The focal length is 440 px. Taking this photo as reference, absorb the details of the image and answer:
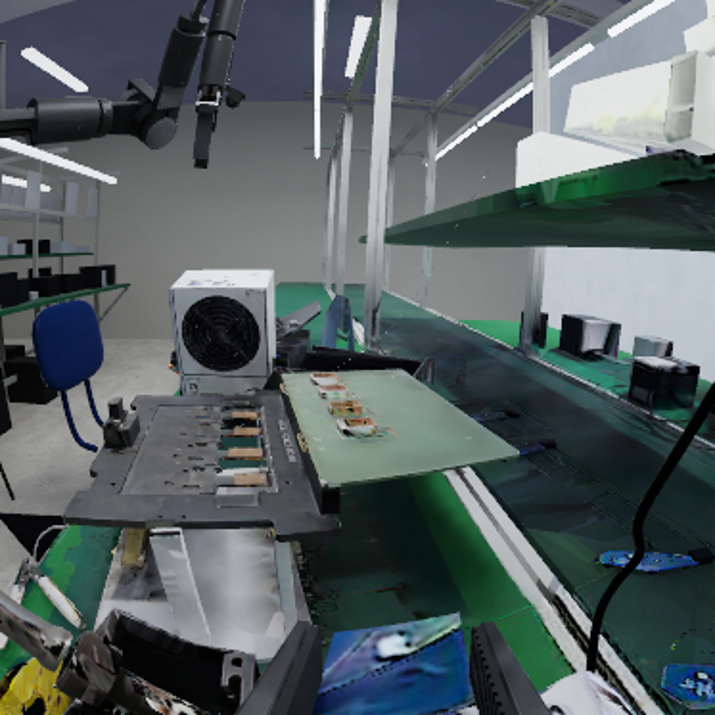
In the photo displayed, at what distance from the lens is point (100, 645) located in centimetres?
15.2

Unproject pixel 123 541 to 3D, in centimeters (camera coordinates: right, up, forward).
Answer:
(-22.6, -17.3, 35.2)

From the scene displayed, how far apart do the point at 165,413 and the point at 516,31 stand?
156.8 cm

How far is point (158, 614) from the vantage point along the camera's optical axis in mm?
274

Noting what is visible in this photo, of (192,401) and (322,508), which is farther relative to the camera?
(192,401)

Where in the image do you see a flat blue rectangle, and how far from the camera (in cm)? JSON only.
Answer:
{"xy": [384, 669], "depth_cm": 11.7}

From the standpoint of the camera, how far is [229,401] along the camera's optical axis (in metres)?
0.462

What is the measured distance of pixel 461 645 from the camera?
4.81 inches

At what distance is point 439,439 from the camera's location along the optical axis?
319 mm

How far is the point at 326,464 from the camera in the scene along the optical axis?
27.6 centimetres

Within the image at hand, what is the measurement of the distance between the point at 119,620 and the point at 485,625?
186 millimetres

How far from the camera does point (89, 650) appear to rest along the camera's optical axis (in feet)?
0.471

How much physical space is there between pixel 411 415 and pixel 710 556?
0.341 m

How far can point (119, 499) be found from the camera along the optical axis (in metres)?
0.249

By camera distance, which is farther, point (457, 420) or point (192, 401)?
point (192, 401)

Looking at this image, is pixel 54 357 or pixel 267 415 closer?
pixel 267 415

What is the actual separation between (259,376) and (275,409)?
181mm

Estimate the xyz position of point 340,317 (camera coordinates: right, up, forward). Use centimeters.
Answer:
(-4.2, 9.7, 105.1)
